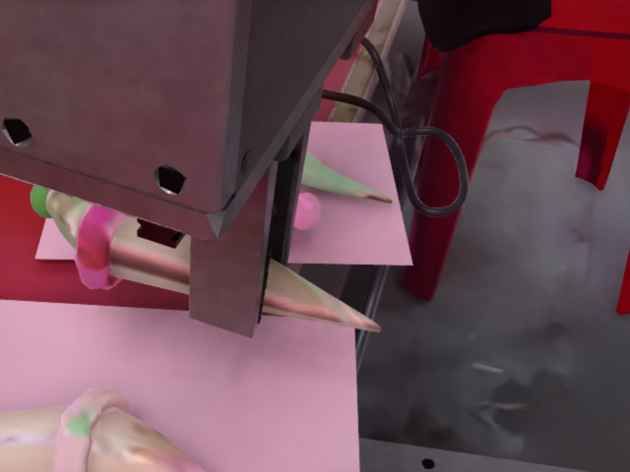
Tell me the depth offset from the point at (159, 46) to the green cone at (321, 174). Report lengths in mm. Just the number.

260

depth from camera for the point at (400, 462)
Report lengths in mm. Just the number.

646

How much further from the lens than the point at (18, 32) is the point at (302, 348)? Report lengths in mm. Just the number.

185

